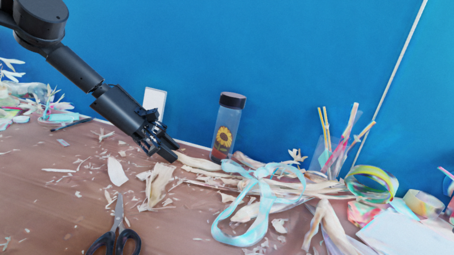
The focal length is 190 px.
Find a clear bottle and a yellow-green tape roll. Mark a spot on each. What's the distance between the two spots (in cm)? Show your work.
Clear bottle: at (231, 119), depth ≈ 46.6 cm
Yellow-green tape roll: at (377, 173), depth ≈ 45.8 cm
Gap in the image plane ≈ 38.2 cm
Depth gap = 46.6 - 45.8 = 0.8 cm
Distance = sqrt(gap in the image plane^2 + depth gap^2) = sqrt(38.2^2 + 0.8^2) = 38.2 cm
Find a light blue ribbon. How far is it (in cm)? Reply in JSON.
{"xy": [261, 228], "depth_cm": 32.1}
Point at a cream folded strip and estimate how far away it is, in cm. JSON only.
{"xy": [331, 224], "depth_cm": 33.5}
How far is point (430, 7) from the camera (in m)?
0.403
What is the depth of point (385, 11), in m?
0.420
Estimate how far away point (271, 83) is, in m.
0.506
